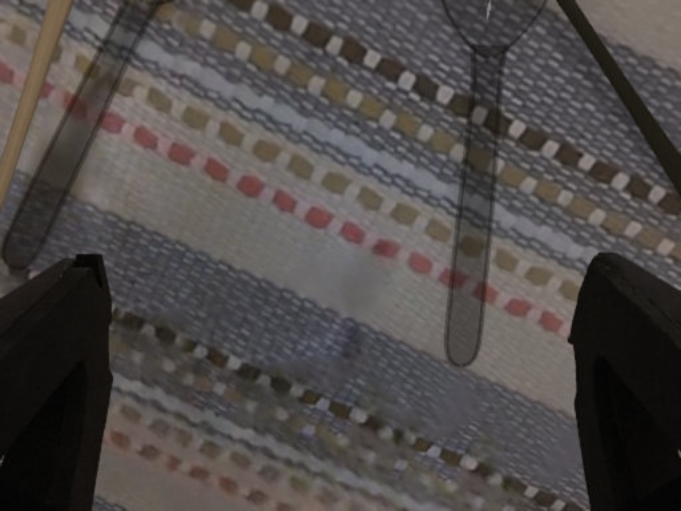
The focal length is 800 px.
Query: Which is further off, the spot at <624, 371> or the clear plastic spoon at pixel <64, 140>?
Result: the clear plastic spoon at pixel <64, 140>
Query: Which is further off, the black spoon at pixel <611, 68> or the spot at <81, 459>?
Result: the black spoon at pixel <611, 68>
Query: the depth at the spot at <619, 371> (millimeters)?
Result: about 91 mm
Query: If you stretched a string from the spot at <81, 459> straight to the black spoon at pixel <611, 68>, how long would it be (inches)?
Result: about 8.2 in
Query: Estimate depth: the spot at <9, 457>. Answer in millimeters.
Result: about 95 mm
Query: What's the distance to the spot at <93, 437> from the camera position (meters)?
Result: about 0.102 m
